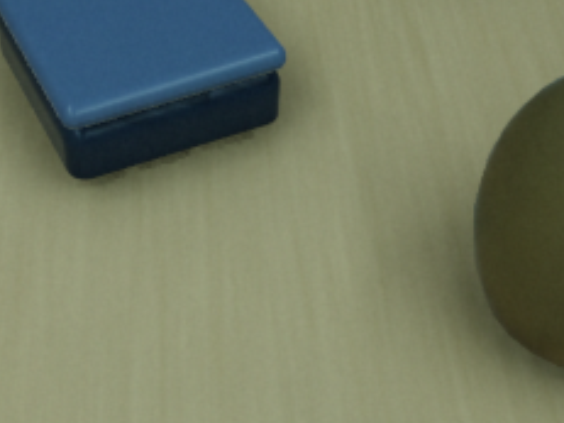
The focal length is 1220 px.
Input: How far back is the surface at <523, 69> relative to the surface at <260, 235>, as seen by the camera? Answer in cm. Reply in plain English.
Output: About 4.6 centimeters.
Input: Could you tell me how far apart the surface at <260, 235> and the surface at <523, 69> really are? Answer in cm. Reply in plain English.
Output: It's about 9.2 centimeters.
Input: The surface at <106, 338> — depth? Answer in cm. Reply in plain English.
Output: It's 25.5 centimeters away.
